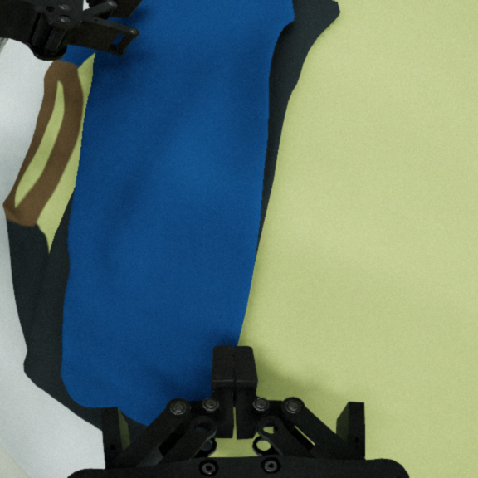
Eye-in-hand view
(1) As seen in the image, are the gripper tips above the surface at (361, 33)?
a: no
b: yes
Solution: a
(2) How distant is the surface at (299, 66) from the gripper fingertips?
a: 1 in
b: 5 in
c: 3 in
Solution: b
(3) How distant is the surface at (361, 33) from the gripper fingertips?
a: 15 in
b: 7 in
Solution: b
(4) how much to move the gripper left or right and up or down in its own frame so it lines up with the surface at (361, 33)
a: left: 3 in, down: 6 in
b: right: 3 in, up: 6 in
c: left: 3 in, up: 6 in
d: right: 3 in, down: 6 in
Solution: b
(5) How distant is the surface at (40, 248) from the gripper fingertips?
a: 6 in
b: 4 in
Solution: a
